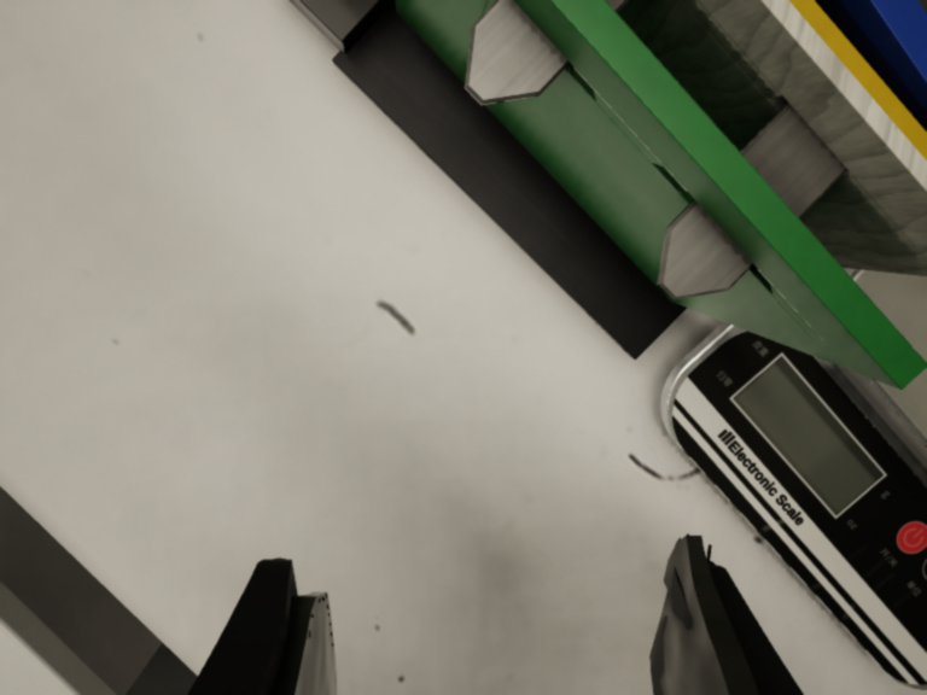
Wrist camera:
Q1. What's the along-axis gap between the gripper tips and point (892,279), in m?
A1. around 0.13 meters

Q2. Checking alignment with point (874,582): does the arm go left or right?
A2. right

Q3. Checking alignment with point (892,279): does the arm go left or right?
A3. right

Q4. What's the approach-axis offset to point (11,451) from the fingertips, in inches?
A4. around 5 inches

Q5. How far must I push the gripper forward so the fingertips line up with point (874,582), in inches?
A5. around 4 inches

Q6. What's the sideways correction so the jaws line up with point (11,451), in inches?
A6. 6 inches to the left

